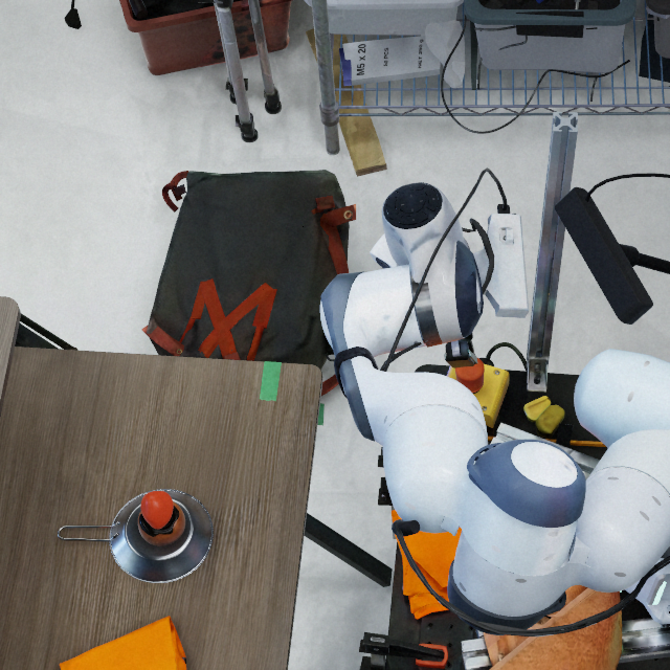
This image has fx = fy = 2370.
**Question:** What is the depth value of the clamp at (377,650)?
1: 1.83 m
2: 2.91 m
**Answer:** 2

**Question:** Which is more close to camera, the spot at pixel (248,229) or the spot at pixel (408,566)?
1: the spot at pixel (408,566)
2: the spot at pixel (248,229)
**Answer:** 1

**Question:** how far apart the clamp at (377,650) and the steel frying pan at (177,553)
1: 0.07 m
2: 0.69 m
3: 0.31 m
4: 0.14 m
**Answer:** 3

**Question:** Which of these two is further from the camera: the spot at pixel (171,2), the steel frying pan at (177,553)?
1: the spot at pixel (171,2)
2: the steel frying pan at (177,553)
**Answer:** 1

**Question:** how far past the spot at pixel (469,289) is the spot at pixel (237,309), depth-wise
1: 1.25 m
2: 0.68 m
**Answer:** 1

